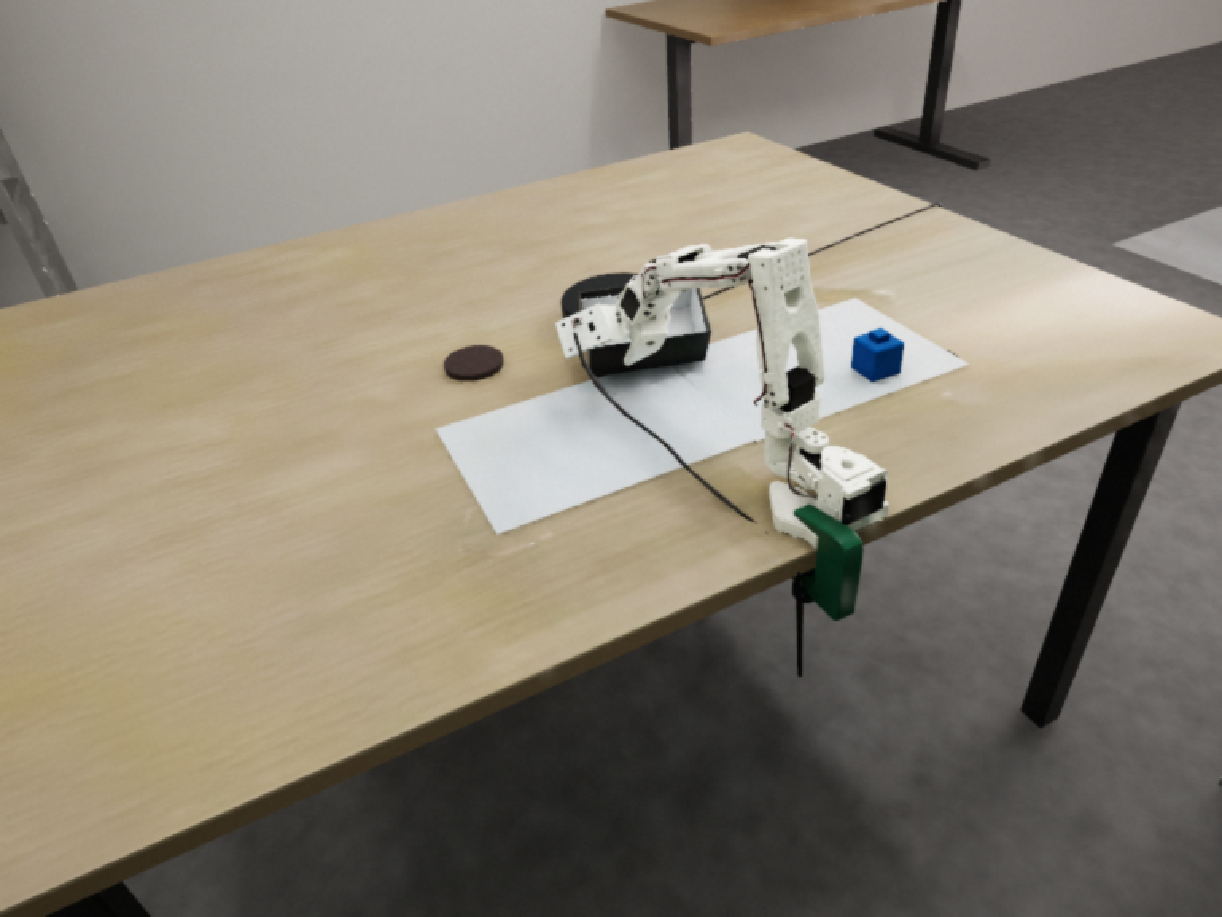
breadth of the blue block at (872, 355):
6 cm.
